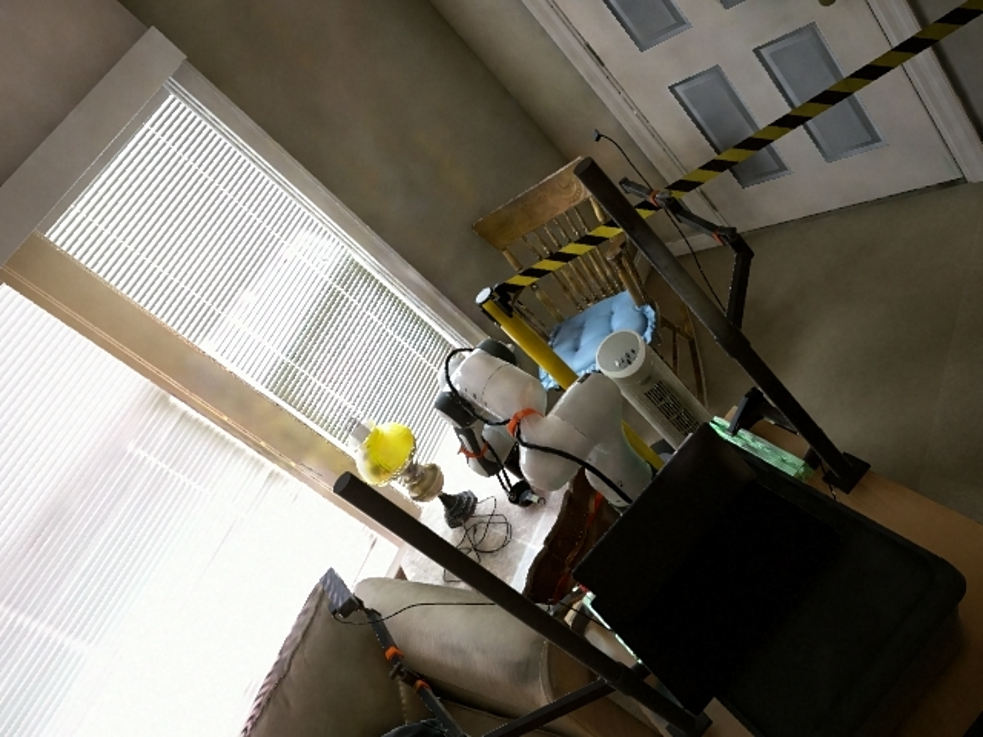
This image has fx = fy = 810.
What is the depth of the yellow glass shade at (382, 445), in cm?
239.2
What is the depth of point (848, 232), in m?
3.030
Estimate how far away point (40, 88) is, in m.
2.230
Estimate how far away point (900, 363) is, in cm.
250.4
